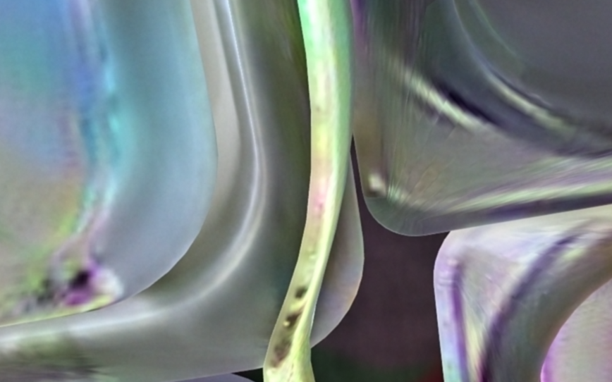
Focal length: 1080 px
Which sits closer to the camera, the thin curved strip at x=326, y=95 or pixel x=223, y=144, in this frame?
the thin curved strip at x=326, y=95
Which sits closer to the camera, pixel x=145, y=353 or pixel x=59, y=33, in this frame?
pixel x=59, y=33
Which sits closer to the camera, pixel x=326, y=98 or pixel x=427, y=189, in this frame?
pixel x=326, y=98
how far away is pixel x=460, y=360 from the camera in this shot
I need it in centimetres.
around 21.1cm
